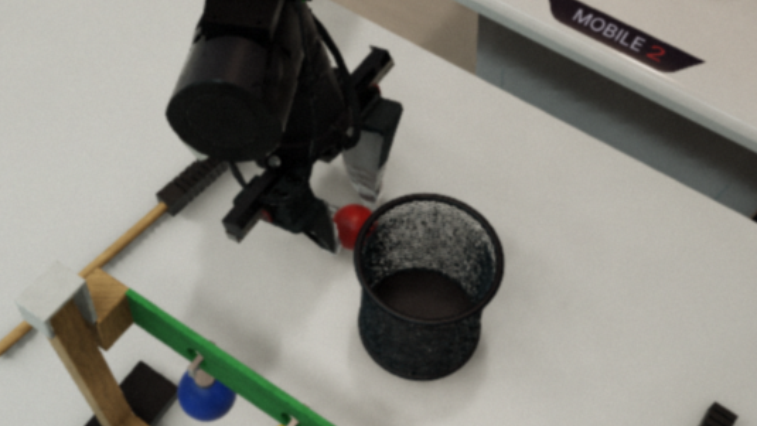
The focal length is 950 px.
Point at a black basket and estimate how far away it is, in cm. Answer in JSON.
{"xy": [405, 310], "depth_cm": 66.0}
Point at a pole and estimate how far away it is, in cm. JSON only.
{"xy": [169, 201], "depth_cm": 69.3}
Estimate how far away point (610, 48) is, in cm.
79.9
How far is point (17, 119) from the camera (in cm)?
75.6
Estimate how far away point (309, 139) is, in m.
0.578
